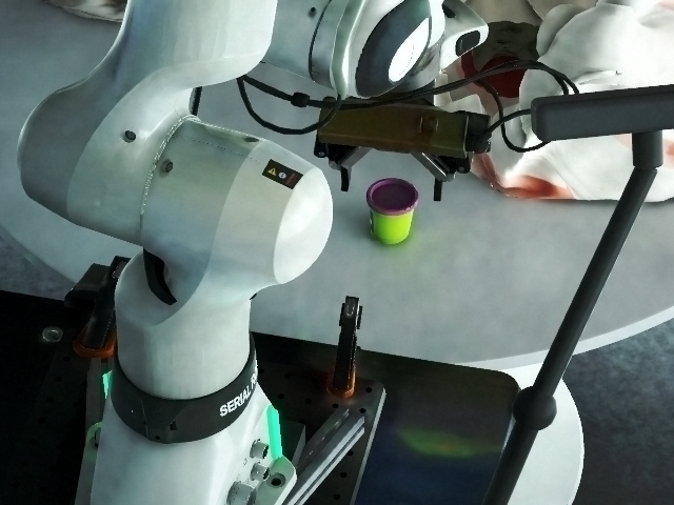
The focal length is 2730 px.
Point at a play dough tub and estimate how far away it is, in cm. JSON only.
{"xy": [401, 224], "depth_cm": 268.6}
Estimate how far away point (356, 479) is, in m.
2.41
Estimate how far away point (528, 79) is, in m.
2.68
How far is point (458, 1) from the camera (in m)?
2.57
